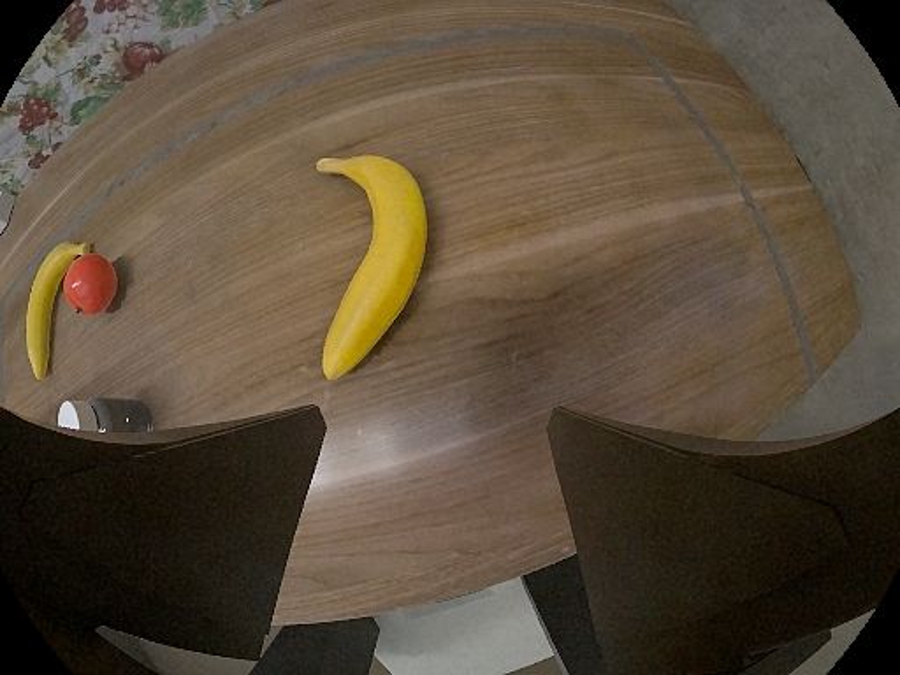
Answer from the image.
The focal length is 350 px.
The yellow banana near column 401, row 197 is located 0.151 metres from the end effector's fingertips.
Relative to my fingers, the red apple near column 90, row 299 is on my left.
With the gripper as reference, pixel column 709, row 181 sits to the right.
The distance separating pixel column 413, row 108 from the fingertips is 0.271 metres.
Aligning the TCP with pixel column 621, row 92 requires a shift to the right.
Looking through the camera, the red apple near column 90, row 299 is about 0.185 metres away.
